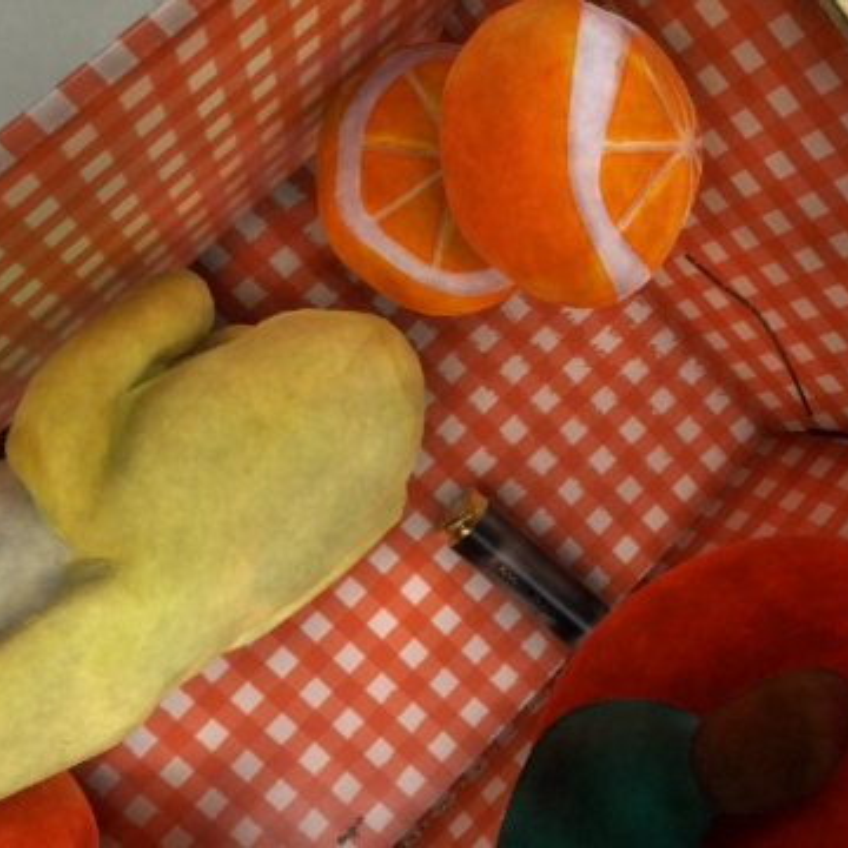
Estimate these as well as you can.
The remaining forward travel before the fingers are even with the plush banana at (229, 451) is 0.044 m.
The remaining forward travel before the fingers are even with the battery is 0.098 m.
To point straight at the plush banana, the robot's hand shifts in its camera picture up.
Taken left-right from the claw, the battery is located 0.046 m to the left.
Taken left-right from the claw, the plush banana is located 0.096 m to the left.
